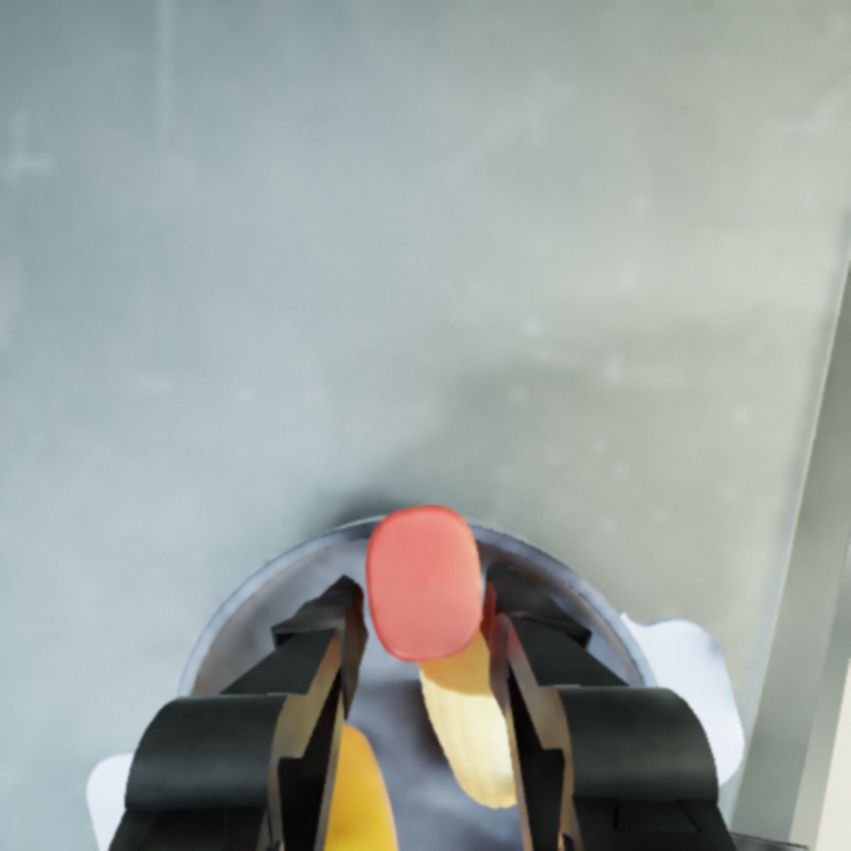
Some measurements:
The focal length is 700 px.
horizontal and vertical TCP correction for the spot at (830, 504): Right by 12.4 cm, up by 0.5 cm.
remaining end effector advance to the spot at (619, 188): 7.3 cm.
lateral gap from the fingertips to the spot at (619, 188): Right by 6.0 cm.
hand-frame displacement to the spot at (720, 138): Right by 9.0 cm, up by 11.2 cm, forward by 7.6 cm.
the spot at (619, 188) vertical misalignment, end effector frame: Up by 9.7 cm.
